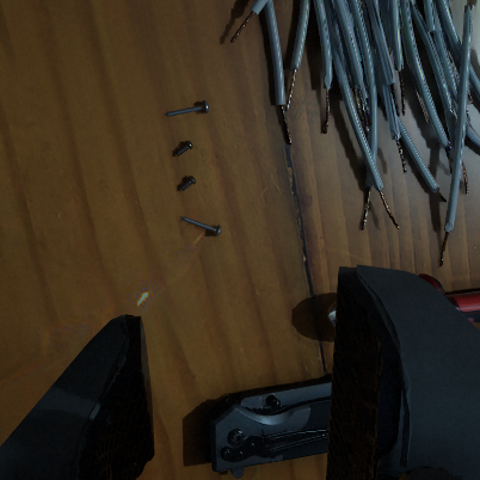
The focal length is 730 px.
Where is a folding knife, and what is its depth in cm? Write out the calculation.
Pixel: (278, 422)
Edges: (264, 391), (275, 461)
Size in the image = √((275 - 264)² + (461 - 391)²) = 71 px
Actual size ≈ 3.5 cm
Distance from the camera = focal length × actual size / size in the image = 730 × 3.5 / 71 = 36.0 cm
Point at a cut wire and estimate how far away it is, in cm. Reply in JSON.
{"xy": [443, 139], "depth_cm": 35.5}
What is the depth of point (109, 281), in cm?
31.5
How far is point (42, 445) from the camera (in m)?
0.10
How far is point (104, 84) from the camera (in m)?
0.30
